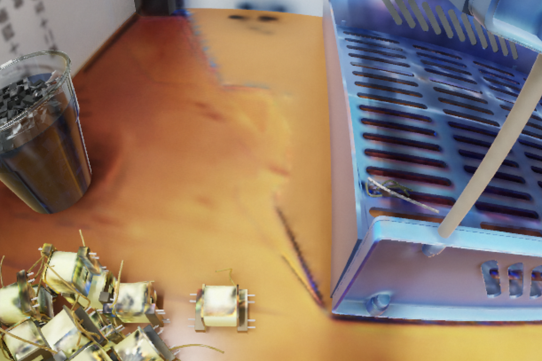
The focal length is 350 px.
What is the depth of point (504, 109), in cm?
21.0
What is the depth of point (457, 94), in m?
0.219
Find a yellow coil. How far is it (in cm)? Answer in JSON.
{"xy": [208, 304], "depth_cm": 12.0}
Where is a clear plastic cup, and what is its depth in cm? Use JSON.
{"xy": [58, 182], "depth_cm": 14.5}
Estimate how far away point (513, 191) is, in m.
0.164
